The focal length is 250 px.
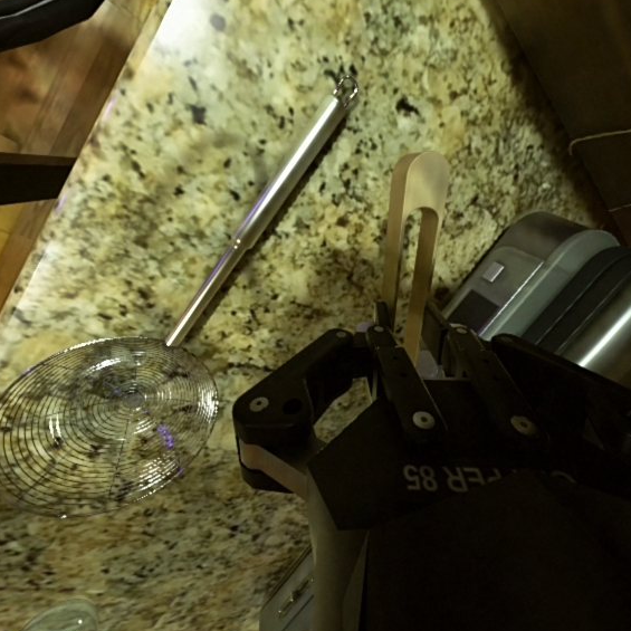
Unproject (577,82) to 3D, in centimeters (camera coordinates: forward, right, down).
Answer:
(14.3, 22.3, -19.9)

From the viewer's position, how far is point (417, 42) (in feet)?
0.481

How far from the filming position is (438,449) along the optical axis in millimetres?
64

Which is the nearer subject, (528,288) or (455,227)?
(528,288)

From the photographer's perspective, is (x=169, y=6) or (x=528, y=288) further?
(x=528, y=288)

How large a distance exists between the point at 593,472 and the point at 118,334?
11.67 inches

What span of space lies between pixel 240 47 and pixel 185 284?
0.180 metres

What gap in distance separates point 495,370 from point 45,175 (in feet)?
2.667

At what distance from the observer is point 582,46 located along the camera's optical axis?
0.399 feet

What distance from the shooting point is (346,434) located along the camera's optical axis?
77mm

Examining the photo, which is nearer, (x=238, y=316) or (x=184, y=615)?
(x=238, y=316)

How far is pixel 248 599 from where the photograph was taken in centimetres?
53.1

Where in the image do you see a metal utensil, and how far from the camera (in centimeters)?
(258, 217), 18.8 centimeters

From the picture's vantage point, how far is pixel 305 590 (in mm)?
431

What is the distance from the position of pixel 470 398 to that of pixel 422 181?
96mm

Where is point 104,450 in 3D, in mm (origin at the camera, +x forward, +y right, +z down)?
(313, -195, 116)

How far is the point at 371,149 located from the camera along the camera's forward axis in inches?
7.29

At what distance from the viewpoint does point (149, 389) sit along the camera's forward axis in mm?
283
